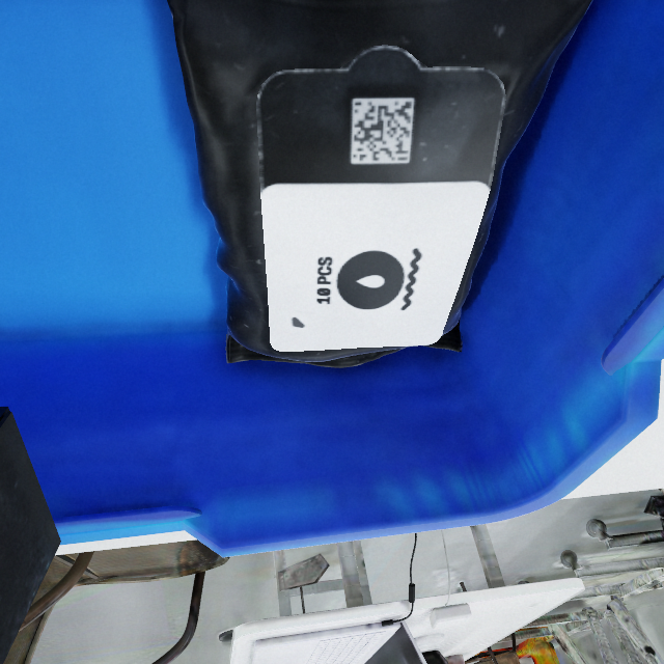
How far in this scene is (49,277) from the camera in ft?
0.613

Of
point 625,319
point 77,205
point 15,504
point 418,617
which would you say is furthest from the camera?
point 418,617

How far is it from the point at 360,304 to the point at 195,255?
0.058 m

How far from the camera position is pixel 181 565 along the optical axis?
55.91 inches

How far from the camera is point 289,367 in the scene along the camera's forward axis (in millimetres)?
213

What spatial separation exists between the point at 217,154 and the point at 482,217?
68mm

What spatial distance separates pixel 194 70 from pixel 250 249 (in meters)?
0.046

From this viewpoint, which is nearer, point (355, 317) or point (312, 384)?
point (355, 317)

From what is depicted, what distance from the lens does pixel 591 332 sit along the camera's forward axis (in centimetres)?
15.7

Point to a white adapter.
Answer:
(458, 617)

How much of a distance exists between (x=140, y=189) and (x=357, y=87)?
73 mm

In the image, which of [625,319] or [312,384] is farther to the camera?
[312,384]

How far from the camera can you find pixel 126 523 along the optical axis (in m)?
0.183

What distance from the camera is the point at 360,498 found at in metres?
0.196

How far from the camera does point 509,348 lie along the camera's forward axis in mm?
189

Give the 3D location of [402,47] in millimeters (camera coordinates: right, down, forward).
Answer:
(14, -58, 122)

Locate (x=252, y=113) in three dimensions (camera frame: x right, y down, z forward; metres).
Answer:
(-0.017, -0.046, 0.125)

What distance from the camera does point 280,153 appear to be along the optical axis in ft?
0.426
